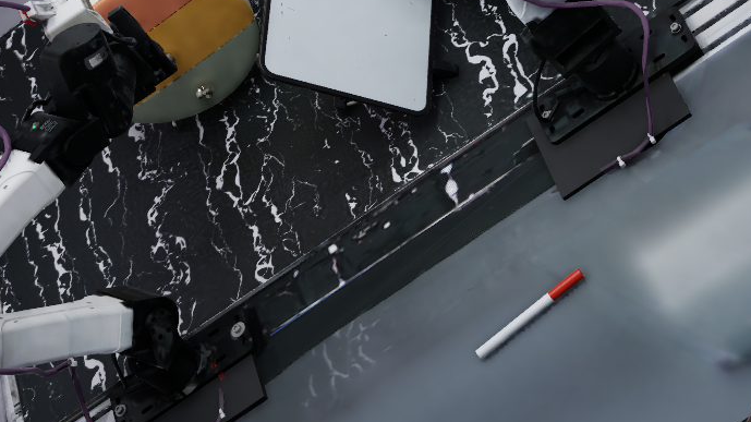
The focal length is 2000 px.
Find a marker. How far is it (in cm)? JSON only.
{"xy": [559, 288], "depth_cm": 212.5}
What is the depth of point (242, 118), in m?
2.532
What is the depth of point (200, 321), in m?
2.385
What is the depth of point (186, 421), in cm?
230.2
